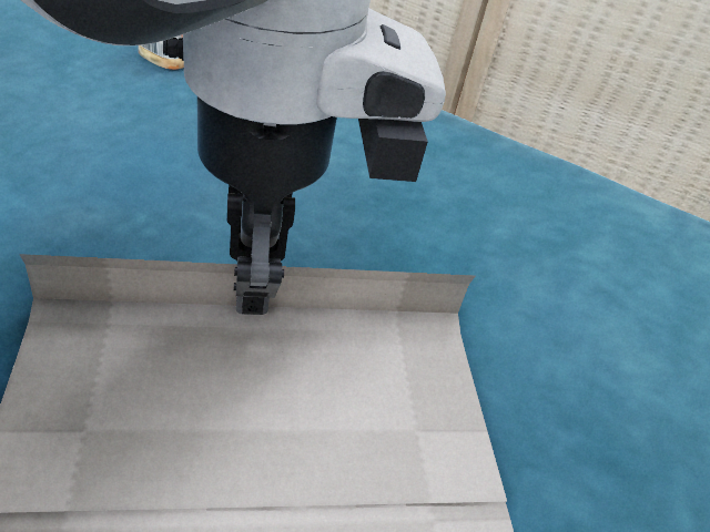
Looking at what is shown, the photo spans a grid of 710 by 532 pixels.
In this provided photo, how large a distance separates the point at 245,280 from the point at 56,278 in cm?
15.2

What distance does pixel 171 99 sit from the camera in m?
0.65

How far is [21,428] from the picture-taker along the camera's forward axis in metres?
0.36

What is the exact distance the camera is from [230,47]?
0.28 metres

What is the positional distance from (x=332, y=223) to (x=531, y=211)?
0.658ft

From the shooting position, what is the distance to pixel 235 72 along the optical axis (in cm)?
28.6

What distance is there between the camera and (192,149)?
0.59 m

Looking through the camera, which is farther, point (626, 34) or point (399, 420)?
point (626, 34)

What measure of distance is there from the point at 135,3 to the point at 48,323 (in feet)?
0.94

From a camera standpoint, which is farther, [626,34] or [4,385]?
[626,34]

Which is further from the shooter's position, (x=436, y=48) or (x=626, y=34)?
(x=436, y=48)

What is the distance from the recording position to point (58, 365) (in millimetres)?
399

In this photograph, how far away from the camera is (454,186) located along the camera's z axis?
621 mm

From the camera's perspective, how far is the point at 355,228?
0.55 m

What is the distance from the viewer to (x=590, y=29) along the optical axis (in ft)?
2.99

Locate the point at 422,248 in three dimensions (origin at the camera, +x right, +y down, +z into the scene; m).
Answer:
(0.058, -0.015, 0.546)

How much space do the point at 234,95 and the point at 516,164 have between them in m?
0.44

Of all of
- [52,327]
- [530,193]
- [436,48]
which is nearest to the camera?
[52,327]

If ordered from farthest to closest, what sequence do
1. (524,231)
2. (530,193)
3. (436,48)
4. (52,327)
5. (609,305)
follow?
(436,48), (530,193), (524,231), (609,305), (52,327)

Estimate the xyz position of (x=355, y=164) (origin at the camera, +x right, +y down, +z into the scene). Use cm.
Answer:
(0.1, -9.9, 62.1)

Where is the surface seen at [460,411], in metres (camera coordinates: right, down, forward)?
(0.070, 0.097, 0.424)

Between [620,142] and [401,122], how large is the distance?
2.618 ft

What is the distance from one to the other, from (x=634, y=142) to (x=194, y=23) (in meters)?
0.93
